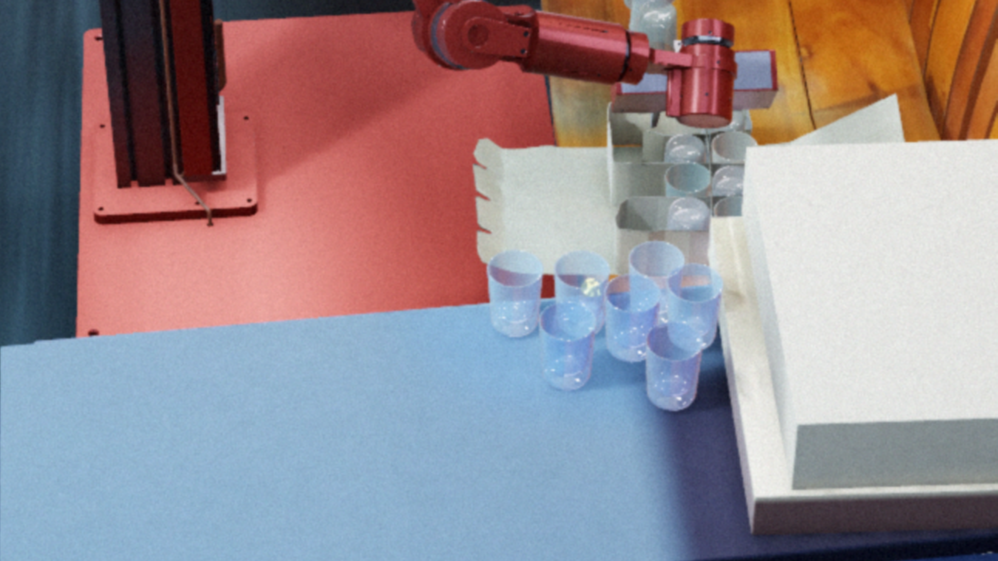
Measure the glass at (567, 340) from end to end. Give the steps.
Real span ≈ 7.7 cm
Endpoints: (567, 301), (567, 390)
Apparent span = 390 − 301 = 89 px
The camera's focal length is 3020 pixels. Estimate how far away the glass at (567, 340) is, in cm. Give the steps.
Depth = focal length × real span ÷ apparent span = 3020 × 7.7 ÷ 89 = 261.3 cm
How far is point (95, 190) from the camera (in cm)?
351.7
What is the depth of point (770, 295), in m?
2.557
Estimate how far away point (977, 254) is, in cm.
257.2
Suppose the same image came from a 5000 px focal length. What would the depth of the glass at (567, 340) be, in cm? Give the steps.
Depth = focal length × real span ÷ apparent span = 5000 × 7.7 ÷ 89 = 432.6 cm
